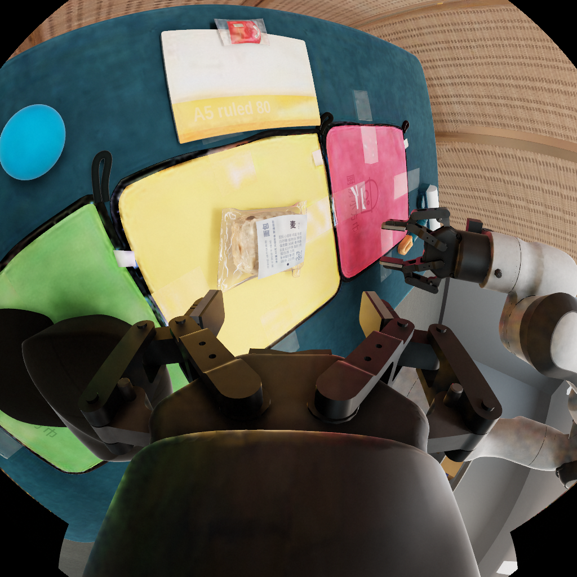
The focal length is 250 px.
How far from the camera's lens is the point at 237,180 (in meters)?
0.27

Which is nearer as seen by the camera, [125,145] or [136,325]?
[136,325]

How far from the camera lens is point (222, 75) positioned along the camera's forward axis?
0.658 ft

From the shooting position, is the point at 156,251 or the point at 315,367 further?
the point at 156,251

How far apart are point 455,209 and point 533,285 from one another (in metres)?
0.68

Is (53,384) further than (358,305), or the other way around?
(358,305)

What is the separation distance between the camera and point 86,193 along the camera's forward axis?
169mm

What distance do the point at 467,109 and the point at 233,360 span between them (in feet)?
2.89

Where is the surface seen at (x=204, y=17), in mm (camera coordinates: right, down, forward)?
(-98, -317, 155)

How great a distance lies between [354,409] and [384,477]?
0.04 m

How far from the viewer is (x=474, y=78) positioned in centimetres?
39.0

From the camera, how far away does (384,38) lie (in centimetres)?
48.4

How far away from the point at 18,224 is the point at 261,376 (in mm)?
262

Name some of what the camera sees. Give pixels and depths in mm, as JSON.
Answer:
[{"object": "red wrapped candy", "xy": [252, 27], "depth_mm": 180}, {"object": "wrapped bread", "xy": [267, 231], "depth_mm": 263}, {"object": "blue ball", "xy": [45, 143], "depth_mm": 97}, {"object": "green cloth", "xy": [74, 246], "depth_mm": 174}, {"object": "pink cloth", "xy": [362, 151], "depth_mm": 386}]

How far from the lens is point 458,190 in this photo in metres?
0.70

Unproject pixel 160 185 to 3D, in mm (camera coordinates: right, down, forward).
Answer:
(-128, -104, 213)

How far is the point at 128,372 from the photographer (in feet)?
0.24

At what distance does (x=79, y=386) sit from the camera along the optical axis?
0.13m
